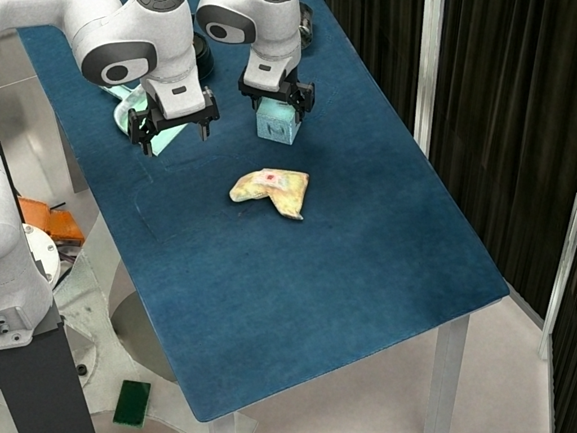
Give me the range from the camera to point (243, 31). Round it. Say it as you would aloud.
two hundred thirty-four centimetres
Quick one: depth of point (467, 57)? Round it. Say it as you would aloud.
two hundred seventy-seven centimetres
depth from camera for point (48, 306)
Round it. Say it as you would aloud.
two hundred thirty-eight centimetres
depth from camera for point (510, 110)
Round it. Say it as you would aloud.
two hundred seventy-three centimetres
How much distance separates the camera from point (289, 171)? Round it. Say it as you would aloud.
two hundred fifty-three centimetres
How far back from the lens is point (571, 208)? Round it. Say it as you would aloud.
two hundred seventy-two centimetres
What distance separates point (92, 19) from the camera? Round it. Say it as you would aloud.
one hundred ninety-seven centimetres
